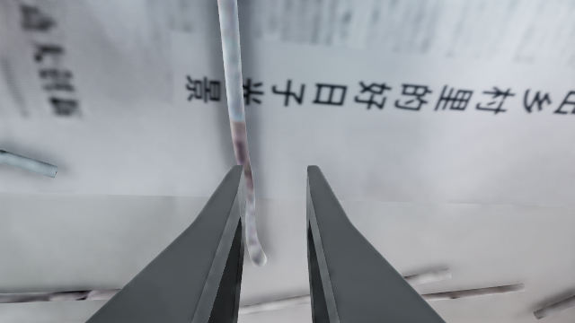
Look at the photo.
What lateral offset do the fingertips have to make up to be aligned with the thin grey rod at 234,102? Left: 13 millimeters.
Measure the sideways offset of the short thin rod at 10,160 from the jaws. Left: 92 millimeters.
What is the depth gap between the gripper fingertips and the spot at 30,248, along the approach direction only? About 28 millimeters.
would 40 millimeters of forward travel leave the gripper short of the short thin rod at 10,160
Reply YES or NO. NO.
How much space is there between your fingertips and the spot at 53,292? About 161 millimeters.
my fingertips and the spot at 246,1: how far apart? About 51 millimeters.
